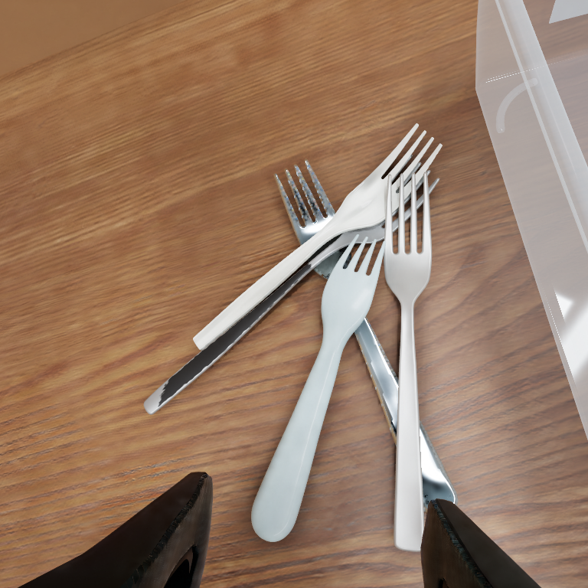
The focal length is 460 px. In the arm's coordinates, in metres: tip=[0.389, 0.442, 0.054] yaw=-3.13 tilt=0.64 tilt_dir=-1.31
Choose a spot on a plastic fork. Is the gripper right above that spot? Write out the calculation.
Plastic fork: at (295, 444)
Going straight down, the gripper lands at: (368, 471)
Error right in the picture ≈ -0.035 m
Error up in the picture ≈ 0.009 m
Picture right, in the arm's axes = (cos(yaw), sin(yaw)) = (cos(-3.13), sin(-3.13)) = (-1.000, -0.012)
Picture up, in the arm's axes = (-sin(yaw), cos(yaw)) = (0.012, -1.000)
Move = error right × picture right + error up × picture up = -0.035 × (-1.000, -0.012) + 0.009 × (0.012, -1.000) = (0.035, -0.009) m
Target = tip + move = (0.389, 0.442) + (0.035, -0.009) = (0.424, 0.433) m
Distance to move = √(0.035² + (-0.009)²) = 0.036 m
Lined up (within 0.02 m)? 0.036 ≥ 0.02, so no
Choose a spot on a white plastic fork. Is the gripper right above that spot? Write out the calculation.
White plastic fork: at (370, 198)
Going straight down, the gripper lands at: (368, 471)
Error right in the picture ≈ -0.004 m
Error up in the picture ≈ 0.142 m
Picture right, in the arm's axes = (cos(yaw), sin(yaw)) = (cos(-3.13), sin(-3.13)) = (-1.000, -0.012)
Picture up, in the arm's axes = (-sin(yaw), cos(yaw)) = (0.012, -1.000)
Move = error right × picture right + error up × picture up = -0.004 × (-1.000, -0.012) + 0.142 × (0.012, -1.000) = (0.006, -0.142) m
Target = tip + move = (0.389, 0.442) + (0.006, -0.142) = (0.395, 0.300) m
Distance to move = √(0.006² + (-0.142)²) = 0.142 m
Lined up (within 0.02 m)? 0.142 ≥ 0.02, so no
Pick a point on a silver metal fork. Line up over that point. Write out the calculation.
Silver metal fork: at (375, 365)
Going straight down, the gripper lands at: (368, 471)
Error right in the picture ≈ 0.002 m
Error up in the picture ≈ 0.050 m
Picture right, in the arm's axes = (cos(yaw), sin(yaw)) = (cos(-3.13), sin(-3.13)) = (-1.000, -0.012)
Picture up, in the arm's axes = (-sin(yaw), cos(yaw)) = (0.012, -1.000)
Move = error right × picture right + error up × picture up = 0.002 × (-1.000, -0.012) + 0.050 × (0.012, -1.000) = (-0.001, -0.050) m
Target = tip + move = (0.389, 0.442) + (-0.001, -0.050) = (0.388, 0.392) m
Distance to move = √((-0.001)² + (-0.050)²) = 0.050 m
Lined up before moving (within 0.02 m)? 0.050 ≥ 0.02, so no
